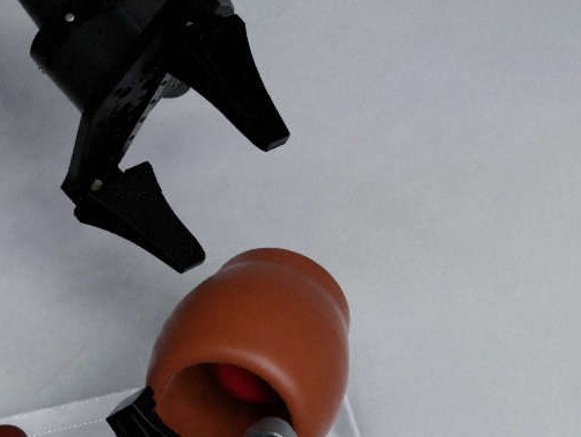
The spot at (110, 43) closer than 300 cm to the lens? Yes
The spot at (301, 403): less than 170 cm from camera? Yes
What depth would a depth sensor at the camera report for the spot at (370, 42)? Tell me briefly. Approximately 143 cm.
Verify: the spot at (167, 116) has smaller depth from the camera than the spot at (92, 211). No
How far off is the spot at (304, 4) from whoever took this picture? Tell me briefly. I'd say 147 cm.
